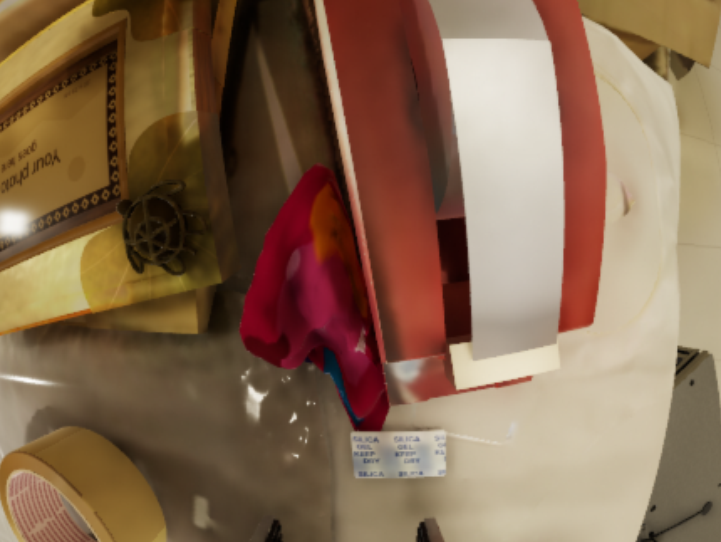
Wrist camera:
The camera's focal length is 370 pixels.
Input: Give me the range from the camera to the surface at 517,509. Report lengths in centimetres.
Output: 16.2 centimetres.
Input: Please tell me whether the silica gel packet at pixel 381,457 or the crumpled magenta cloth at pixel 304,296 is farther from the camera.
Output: The silica gel packet.
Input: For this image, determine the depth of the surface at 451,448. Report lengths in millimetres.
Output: 165 millimetres.
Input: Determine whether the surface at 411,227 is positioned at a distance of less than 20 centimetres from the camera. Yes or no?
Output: Yes.
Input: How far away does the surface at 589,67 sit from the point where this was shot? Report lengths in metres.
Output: 0.071 metres.
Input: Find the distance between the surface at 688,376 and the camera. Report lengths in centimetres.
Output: 36.0 centimetres.
